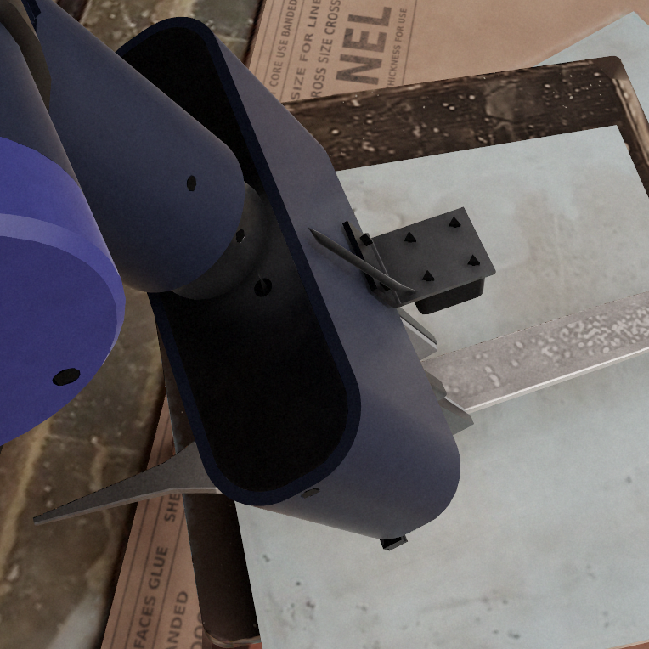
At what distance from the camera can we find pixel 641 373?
1.797ft

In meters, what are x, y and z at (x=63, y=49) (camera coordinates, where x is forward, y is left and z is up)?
(0.232, 0.053, 0.056)

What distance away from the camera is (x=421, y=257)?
376mm

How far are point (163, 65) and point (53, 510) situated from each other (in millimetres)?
189

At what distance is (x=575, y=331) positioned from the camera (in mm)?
493

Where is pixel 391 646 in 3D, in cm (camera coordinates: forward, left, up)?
(48.2, -2.8, -13.6)

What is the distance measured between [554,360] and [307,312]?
21.2 cm

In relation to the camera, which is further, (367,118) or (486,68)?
(486,68)

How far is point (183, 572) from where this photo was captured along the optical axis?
0.994 meters

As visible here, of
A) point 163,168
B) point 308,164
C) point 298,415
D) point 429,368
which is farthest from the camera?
point 429,368

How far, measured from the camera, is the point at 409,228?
1.252 ft

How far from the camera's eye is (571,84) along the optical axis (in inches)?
25.90

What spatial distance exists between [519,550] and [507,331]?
11.1 centimetres

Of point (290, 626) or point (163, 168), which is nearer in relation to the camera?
point (163, 168)

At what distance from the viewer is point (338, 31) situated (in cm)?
131.1

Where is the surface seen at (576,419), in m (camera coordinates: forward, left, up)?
(0.535, -0.119, -0.045)

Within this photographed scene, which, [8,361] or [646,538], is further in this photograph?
[646,538]

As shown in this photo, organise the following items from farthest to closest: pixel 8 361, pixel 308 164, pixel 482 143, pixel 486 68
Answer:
1. pixel 486 68
2. pixel 482 143
3. pixel 308 164
4. pixel 8 361

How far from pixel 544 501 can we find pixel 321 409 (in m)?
0.252

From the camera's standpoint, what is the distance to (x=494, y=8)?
52.51 inches

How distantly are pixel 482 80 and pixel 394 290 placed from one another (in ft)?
1.092

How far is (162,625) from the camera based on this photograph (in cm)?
97.1

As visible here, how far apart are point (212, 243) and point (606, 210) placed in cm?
35.5
